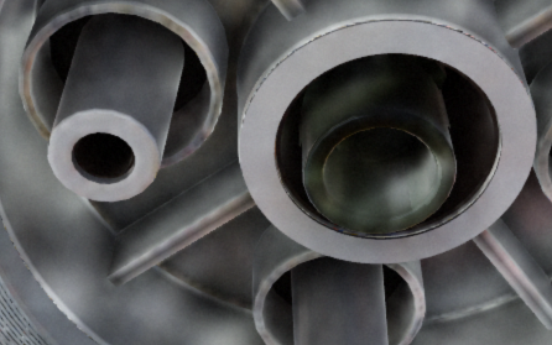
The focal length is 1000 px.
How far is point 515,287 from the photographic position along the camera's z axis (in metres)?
0.11

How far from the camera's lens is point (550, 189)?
0.10 meters

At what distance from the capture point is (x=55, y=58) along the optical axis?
10.5cm

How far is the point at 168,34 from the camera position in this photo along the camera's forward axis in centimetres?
10.1

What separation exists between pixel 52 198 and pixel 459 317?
0.05m

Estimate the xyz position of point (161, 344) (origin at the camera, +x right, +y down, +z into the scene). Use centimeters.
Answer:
(-1.3, 2.0, 11.6)

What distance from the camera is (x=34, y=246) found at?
10.4 centimetres

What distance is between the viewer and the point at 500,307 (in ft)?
0.41

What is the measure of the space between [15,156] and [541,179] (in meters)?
0.05

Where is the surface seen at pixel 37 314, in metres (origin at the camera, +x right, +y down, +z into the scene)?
(-0.024, 0.014, 0.101)

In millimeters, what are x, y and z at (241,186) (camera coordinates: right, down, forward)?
(-4, 1, 108)

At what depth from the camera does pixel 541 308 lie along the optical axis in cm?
11.6

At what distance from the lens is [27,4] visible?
0.10 metres

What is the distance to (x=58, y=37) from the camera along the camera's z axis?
0.340ft
